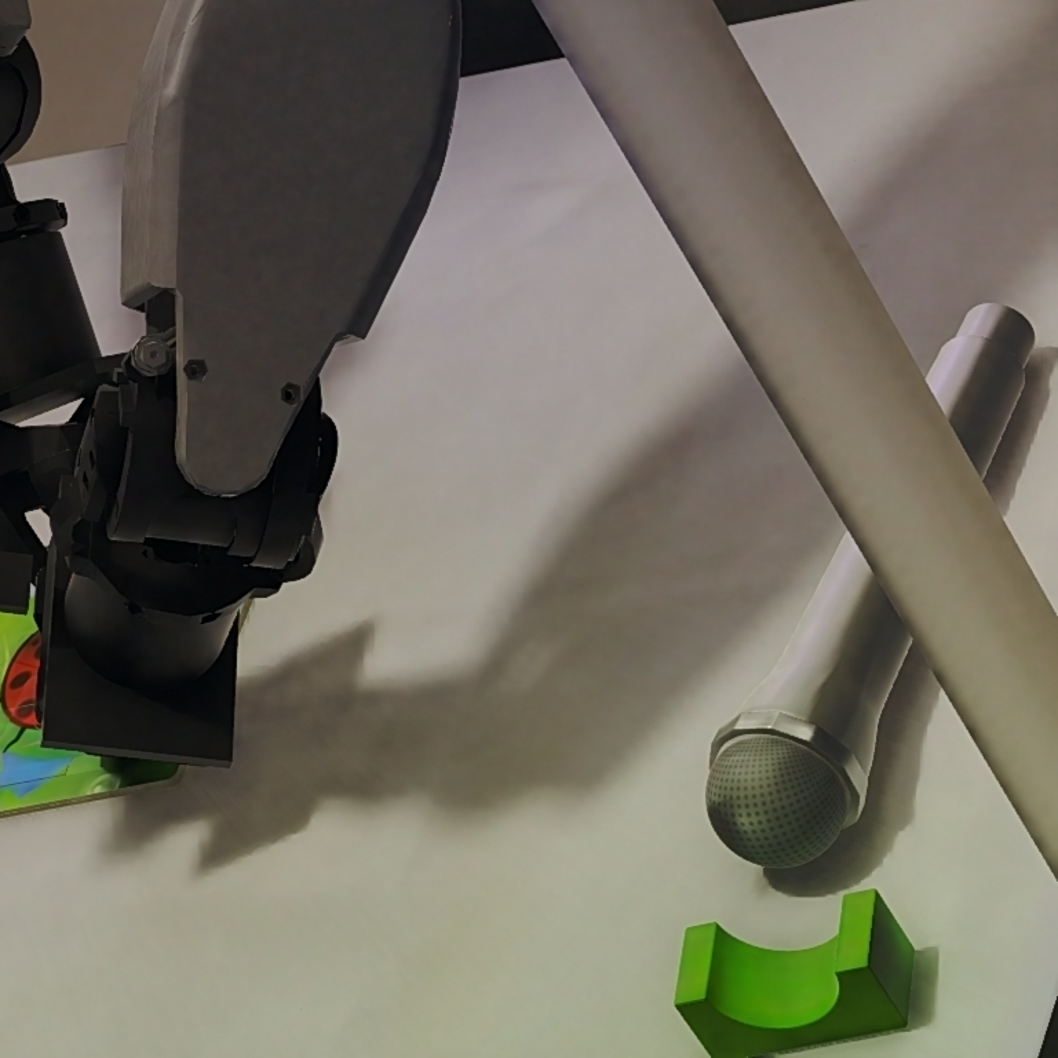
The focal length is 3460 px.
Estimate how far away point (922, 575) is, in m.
0.531
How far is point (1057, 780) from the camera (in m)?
0.557
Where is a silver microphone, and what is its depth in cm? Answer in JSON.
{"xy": [813, 744], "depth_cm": 103.1}
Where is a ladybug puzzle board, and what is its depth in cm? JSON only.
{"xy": [76, 790], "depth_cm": 127.5}
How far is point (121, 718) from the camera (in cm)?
117.3
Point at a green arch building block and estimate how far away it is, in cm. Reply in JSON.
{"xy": [838, 998], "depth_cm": 98.4}
